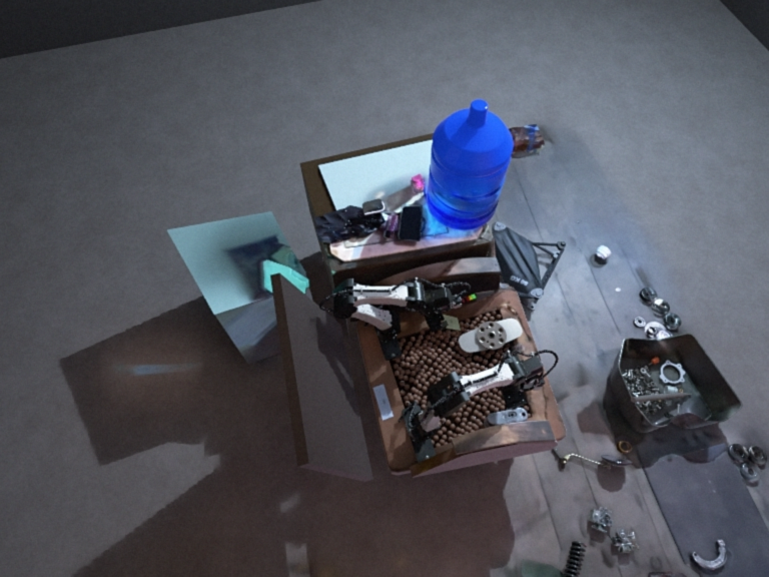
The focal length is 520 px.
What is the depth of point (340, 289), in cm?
171.8
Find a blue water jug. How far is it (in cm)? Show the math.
Position in the image: (453, 190)
Opposite edges: (430, 155), (505, 173)
Size in pixels = √((505 − 430)² + (173 − 155)²) = 77 px
Physical size ≈ 25.9 cm
Distance = focal length × physical size ÷ size in pixels = 520 × 25.9 ÷ 77 = 174.9 cm
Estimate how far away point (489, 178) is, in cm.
170.4
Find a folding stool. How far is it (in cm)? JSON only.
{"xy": [512, 245], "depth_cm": 260.2}
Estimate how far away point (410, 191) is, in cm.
205.8
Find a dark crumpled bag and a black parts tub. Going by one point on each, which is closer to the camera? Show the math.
Dark crumpled bag: at (334, 232), depth ≈ 195.0 cm
Black parts tub: at (687, 352), depth ≈ 238.9 cm
Depths: 195.0 < 238.9
Answer: dark crumpled bag
